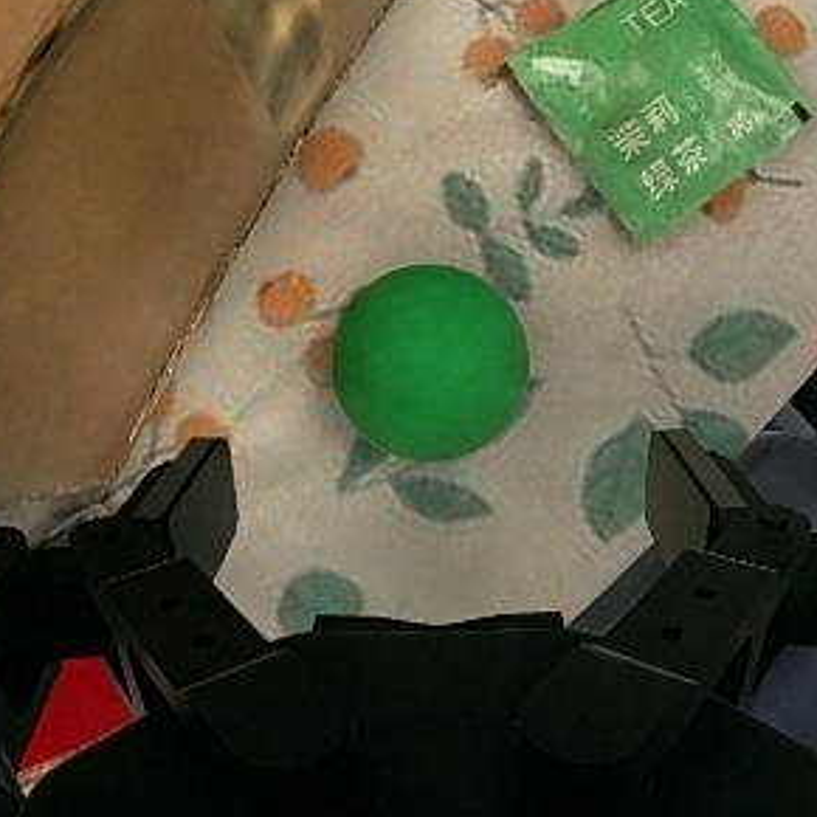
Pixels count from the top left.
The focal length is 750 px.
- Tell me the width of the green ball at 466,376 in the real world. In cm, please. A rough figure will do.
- ~6 centimetres
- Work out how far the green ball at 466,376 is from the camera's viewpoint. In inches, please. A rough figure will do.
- ~8 inches
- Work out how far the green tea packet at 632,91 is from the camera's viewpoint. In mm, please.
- ~271 millimetres
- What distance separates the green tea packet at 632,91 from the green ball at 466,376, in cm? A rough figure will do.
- ~13 centimetres
